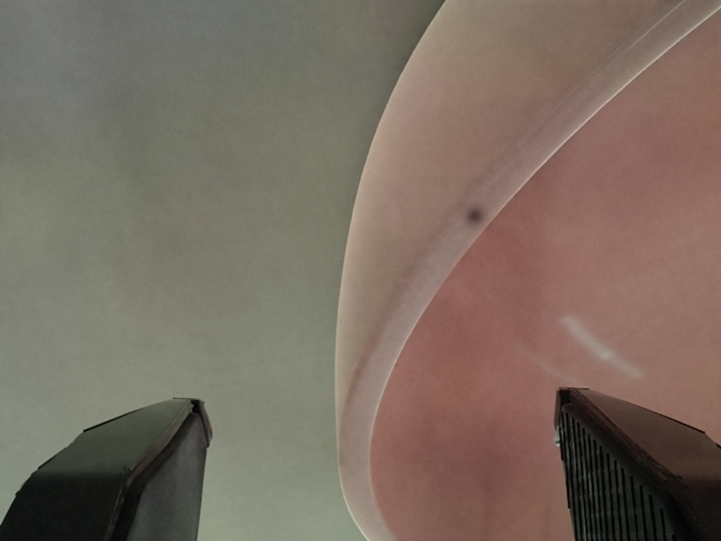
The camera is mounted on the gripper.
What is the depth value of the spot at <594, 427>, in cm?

7.3 cm.

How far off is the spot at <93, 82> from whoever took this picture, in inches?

Looks like 4.1 in.

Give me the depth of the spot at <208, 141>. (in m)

I'd say 0.116 m.

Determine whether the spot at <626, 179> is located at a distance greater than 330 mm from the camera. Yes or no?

No.

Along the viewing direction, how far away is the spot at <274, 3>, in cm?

10.2 cm.

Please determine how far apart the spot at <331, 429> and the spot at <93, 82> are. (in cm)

I'd say 10.6 cm.

